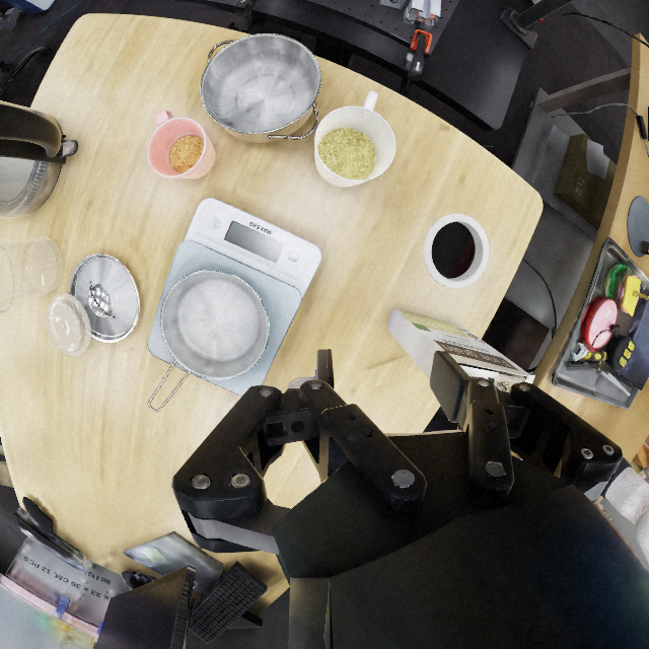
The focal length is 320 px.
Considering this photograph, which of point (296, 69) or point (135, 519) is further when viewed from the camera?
point (135, 519)

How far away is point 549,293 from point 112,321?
1498 mm

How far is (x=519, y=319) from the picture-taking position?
1.15m

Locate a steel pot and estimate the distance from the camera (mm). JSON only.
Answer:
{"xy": [244, 72], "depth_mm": 277}

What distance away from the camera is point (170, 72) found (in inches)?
10.49

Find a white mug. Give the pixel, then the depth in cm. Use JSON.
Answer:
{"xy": [338, 120], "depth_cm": 26.2}

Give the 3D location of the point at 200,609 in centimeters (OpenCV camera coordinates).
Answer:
(-30.1, 69.1, 50.2)

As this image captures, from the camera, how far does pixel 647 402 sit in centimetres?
63.9

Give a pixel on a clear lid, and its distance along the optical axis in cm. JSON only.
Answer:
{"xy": [70, 334], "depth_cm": 33.0}

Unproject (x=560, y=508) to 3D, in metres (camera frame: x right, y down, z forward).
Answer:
(0.035, 0.027, 0.032)

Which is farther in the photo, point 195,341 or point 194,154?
point 195,341

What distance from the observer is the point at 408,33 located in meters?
0.32

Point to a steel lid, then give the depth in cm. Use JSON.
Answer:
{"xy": [102, 279], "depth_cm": 33.1}

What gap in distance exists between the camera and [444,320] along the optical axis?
0.38 metres

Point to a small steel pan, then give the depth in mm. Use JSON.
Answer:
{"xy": [219, 329], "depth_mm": 343}

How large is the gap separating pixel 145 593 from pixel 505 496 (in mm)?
737

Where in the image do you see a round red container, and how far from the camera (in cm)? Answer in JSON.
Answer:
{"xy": [605, 316], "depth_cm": 47.7}

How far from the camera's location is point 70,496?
45.8 cm

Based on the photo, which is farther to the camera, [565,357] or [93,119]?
[565,357]

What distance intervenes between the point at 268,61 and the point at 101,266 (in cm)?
32.1

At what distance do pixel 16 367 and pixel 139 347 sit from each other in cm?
29.4

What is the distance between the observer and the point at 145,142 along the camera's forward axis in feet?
0.96

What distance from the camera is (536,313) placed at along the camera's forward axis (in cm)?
116.8
